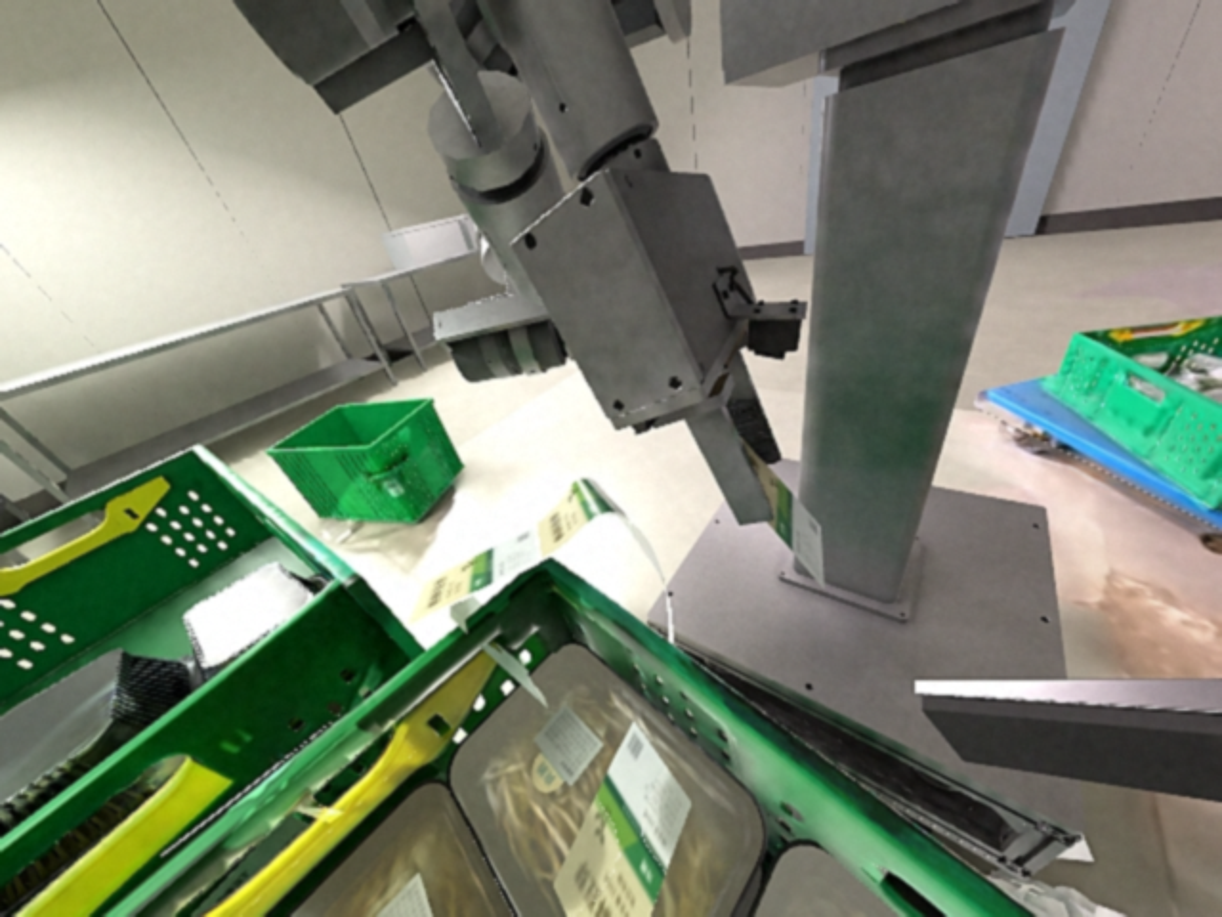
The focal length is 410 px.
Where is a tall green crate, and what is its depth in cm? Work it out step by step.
Position in the image: (411, 447)
Edge pixels: (309, 504), (442, 422)
Apparent size = sqrt((442 - 309)^2 + (504 - 422)^2) = 156 px
Real size ≈ 72.1 cm
Depth = focal length * real size / apparent size = 410 * 72.1 / 156 = 189.5 cm
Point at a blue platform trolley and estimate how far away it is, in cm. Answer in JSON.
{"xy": [1030, 402], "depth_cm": 136.3}
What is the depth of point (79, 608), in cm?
60.7
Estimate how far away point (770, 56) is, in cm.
35.6
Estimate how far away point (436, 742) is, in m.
0.275
